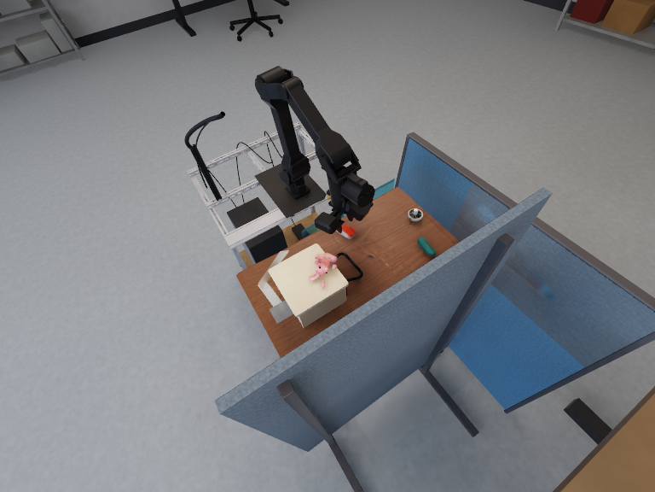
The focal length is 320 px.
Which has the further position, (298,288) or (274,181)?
(274,181)

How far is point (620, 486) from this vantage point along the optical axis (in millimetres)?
578

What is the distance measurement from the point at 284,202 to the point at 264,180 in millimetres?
138

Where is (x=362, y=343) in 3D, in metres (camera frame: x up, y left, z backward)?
(-0.184, -0.067, -0.598)

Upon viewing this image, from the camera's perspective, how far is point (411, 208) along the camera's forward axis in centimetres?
101.9

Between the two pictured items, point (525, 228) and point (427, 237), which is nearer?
point (525, 228)

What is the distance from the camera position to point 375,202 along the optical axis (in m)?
1.049

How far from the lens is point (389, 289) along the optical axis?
1.729ft

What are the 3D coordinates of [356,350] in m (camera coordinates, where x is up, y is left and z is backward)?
(-0.200, -0.056, -0.608)

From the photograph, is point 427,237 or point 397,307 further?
point 427,237

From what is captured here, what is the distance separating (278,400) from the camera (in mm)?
545

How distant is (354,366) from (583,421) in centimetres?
115.4

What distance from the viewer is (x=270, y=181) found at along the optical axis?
1.137 m

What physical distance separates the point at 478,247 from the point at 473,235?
2.7 cm

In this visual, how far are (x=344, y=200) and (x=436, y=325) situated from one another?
1.408 ft

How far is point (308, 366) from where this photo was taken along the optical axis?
1.672 feet

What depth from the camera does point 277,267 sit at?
31.79 inches
